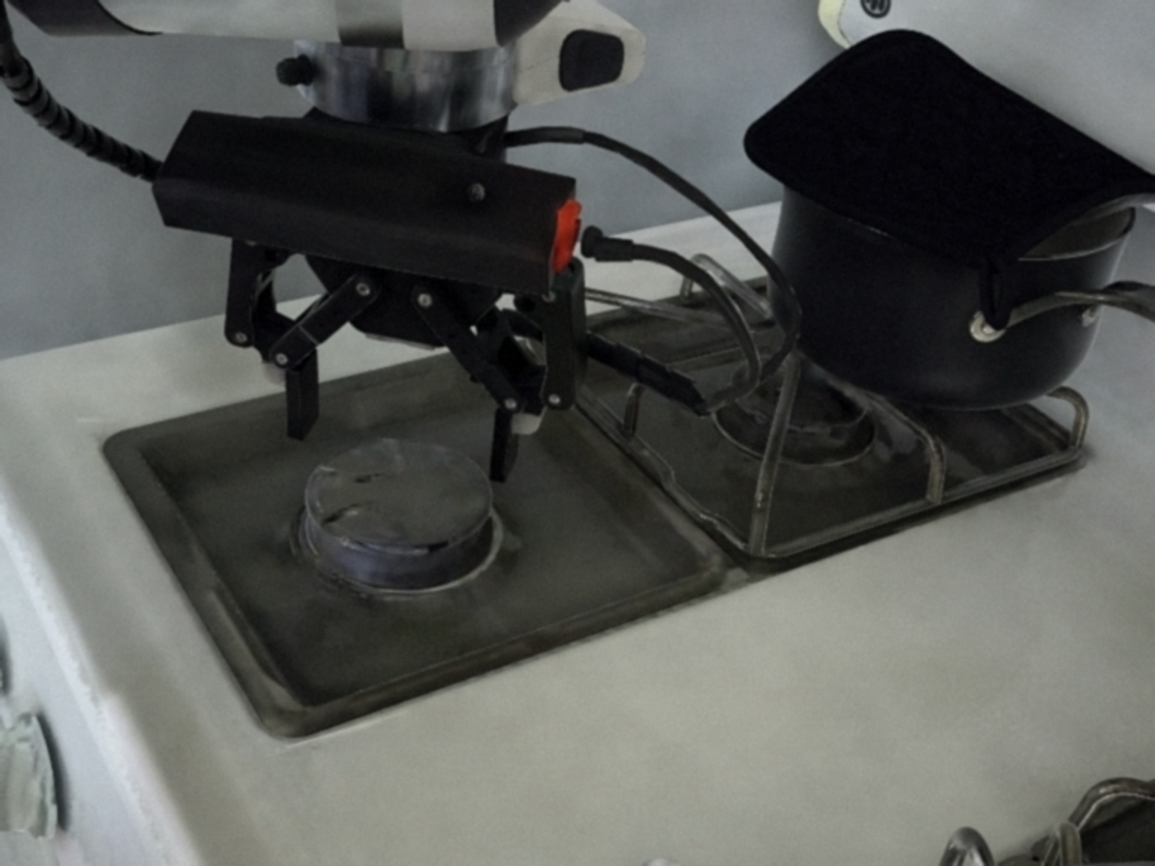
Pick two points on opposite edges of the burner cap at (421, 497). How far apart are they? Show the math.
True span ≈ 8.3 cm
Endpoints: (305, 497), (491, 497)
Apparent span = 491 - 305 = 186 px
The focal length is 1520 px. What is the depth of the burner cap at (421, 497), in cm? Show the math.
Depth = focal length × true span / apparent span = 1520 × 8.3 / 186 = 67.8 cm
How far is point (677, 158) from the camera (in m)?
0.955
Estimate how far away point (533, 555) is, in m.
0.699
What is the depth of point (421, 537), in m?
0.659
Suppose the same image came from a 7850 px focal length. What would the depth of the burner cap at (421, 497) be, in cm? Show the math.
Depth = focal length × true span / apparent span = 7850 × 8.3 / 186 = 350.3 cm
